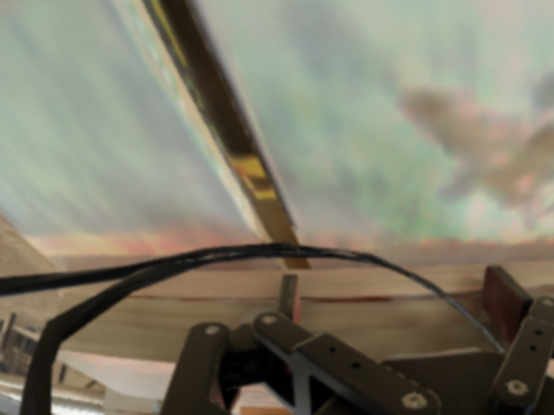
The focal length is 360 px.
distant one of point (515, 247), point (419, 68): point (515, 247)
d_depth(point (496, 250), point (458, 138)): 5 cm
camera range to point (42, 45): 9 cm
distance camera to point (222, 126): 14 cm
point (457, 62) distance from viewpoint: 9 cm
